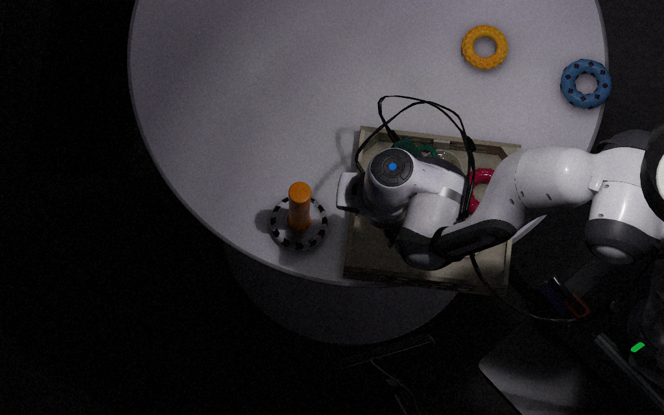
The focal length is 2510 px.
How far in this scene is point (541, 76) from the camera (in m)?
4.735

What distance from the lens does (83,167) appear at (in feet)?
18.967

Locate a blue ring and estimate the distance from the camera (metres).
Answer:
(570, 95), 4.698 metres

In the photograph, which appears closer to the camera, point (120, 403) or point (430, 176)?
point (430, 176)

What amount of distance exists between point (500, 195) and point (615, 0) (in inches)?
79.32

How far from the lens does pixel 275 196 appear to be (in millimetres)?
4650

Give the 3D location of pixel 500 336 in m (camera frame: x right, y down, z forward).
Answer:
(0.381, 0.291, 5.683)

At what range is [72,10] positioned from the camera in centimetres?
589.7

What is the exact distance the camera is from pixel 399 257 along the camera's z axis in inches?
181.73

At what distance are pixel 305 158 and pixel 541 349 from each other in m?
0.564

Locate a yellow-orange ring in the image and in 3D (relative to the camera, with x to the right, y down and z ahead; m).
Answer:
[478, 64], at (0.276, -0.269, 4.719)

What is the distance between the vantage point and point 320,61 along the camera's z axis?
4.735m

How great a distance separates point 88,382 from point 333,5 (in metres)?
1.285

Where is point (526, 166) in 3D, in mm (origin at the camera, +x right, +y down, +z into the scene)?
(308, -64, 3969)

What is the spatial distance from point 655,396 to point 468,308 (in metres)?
1.228

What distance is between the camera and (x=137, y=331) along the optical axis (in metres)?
5.672

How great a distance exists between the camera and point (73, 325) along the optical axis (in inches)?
223.34

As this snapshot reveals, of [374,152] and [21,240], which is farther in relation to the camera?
[21,240]

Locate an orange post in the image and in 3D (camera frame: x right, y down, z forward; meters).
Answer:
(292, 214), at (-0.071, 0.012, 4.525)

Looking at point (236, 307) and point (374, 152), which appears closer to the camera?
point (374, 152)
